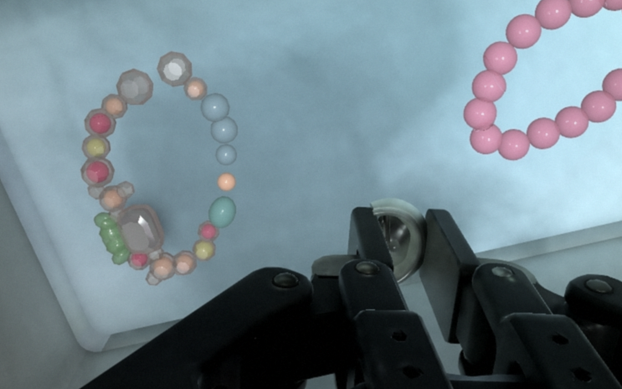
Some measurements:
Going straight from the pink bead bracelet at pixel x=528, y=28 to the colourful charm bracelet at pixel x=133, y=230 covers 17 cm.
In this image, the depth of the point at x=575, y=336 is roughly 10 cm.
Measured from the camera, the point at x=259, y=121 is 23 cm away.
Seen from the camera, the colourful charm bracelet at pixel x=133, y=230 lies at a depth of 23 cm.
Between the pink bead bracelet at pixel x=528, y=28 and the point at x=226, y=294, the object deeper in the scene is the pink bead bracelet at pixel x=528, y=28.
